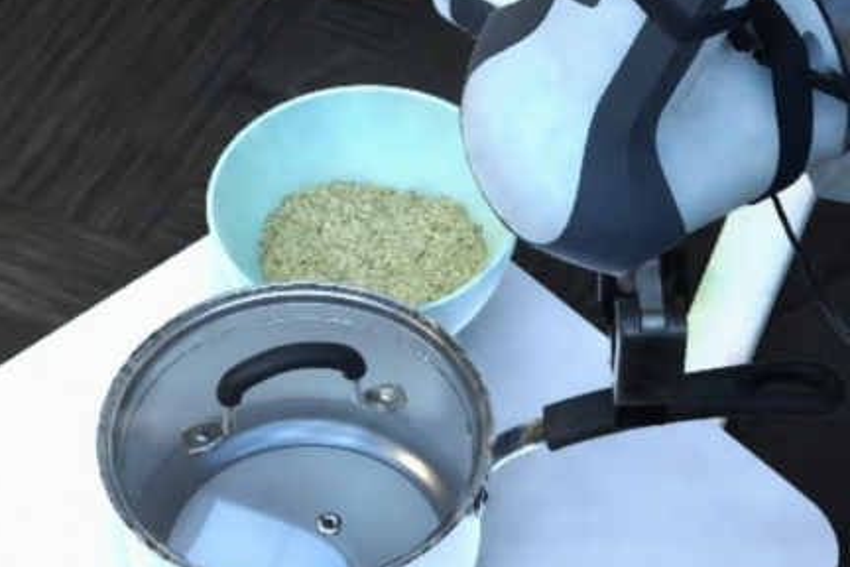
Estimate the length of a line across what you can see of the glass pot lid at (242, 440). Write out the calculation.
Actual size ≈ 16.8 cm
Opposite edges: (106, 440), (487, 440)
Apparent size = 487 - 106 = 381 px
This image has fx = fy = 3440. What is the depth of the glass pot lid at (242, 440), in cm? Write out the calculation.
Distance = focal length · actual size / apparent size = 3440 · 16.8 / 381 = 151.7 cm
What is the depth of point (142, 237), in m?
2.58
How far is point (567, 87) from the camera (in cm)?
112.8
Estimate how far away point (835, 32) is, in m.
1.16
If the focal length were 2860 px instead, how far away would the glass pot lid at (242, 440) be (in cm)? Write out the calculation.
Distance = focal length · actual size / apparent size = 2860 · 16.8 / 381 = 126.1 cm
